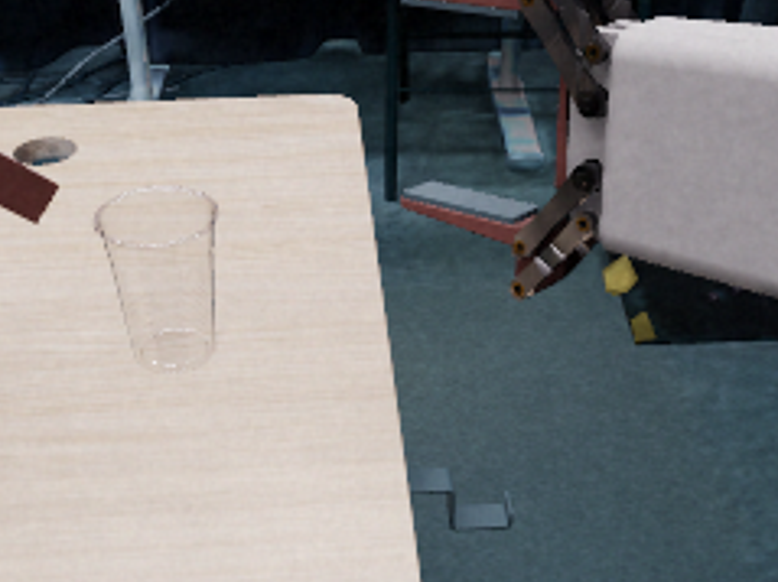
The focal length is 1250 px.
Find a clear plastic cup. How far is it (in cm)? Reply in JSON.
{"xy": [170, 317], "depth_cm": 71.0}
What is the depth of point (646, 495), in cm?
164.9
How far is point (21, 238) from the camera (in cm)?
86.7
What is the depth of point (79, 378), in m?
0.738
